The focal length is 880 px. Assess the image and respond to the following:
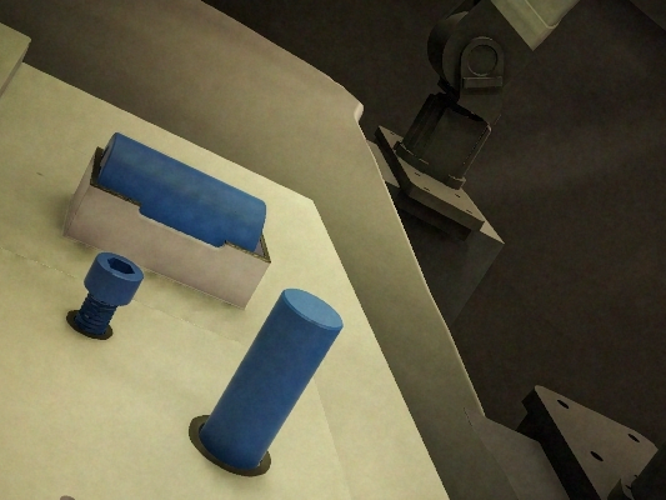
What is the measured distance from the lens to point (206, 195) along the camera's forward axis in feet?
0.986

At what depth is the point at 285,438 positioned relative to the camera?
22.9 cm

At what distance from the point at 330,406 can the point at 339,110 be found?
2.144 ft

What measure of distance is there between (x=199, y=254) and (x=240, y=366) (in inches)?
3.96

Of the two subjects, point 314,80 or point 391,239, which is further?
point 314,80

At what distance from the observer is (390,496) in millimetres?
249

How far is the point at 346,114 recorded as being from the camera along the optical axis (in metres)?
0.908

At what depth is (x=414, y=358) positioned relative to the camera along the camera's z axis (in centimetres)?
38.3

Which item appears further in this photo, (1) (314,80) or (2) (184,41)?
(1) (314,80)

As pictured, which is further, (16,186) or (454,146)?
(454,146)

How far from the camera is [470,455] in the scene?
32.2 centimetres

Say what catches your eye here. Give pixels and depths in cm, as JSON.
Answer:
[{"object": "small blue fastener", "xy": [111, 288], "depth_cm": 21.8}, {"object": "large blue cylinder", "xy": [216, 205], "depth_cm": 30.1}]

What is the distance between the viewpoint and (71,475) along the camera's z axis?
173 millimetres

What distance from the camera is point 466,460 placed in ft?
1.036

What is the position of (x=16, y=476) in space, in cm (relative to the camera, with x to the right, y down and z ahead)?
(-5.9, 4.2, 16.5)

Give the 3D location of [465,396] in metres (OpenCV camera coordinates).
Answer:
(0.056, 0.062, 0.376)
